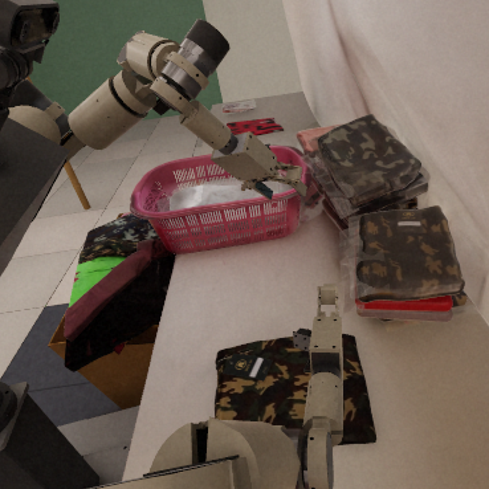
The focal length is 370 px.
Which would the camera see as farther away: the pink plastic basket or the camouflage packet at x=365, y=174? pink plastic basket
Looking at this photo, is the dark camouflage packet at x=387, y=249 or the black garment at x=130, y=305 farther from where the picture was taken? black garment
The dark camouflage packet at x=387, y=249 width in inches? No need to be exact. 9
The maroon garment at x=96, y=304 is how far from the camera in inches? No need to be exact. 36
